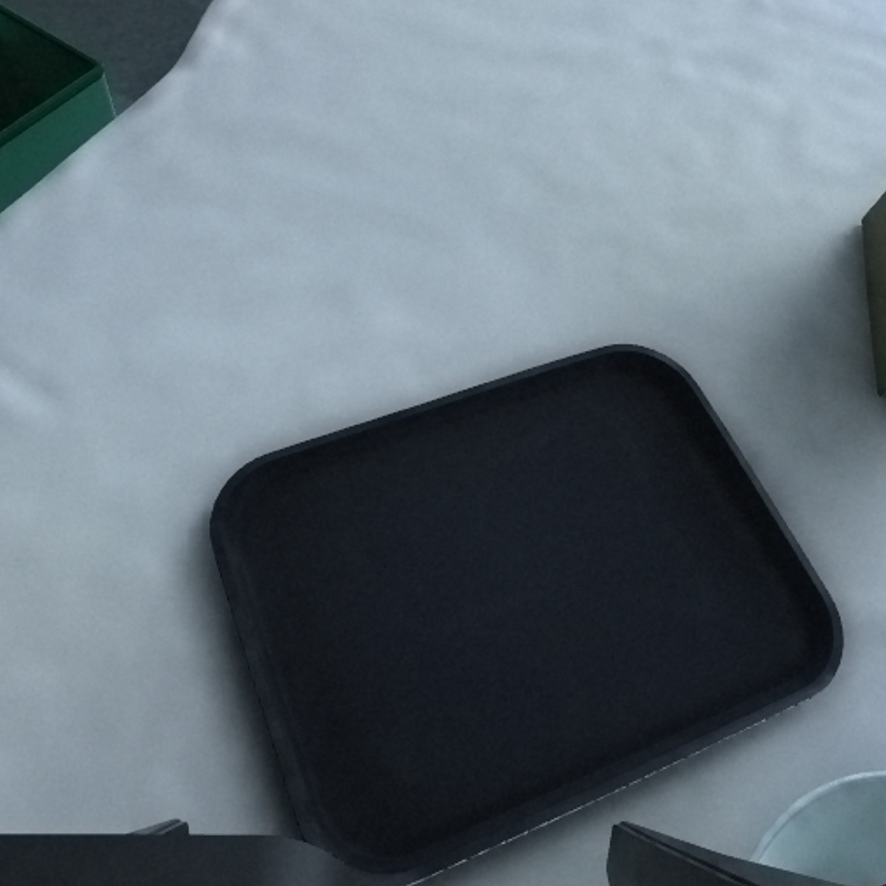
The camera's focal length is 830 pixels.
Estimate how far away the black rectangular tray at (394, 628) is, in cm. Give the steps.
True size ≈ 20.7 cm
Edges: (260, 705), (758, 478)
Size in the image = sqrt((758 - 260)^2 + (705 - 478)^2) = 547 px
Depth = focal length * true size / size in the image = 830 * 20.7 / 547 = 31.4 cm
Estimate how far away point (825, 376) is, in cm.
37.4
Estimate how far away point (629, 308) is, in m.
0.382
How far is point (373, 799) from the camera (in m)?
0.271
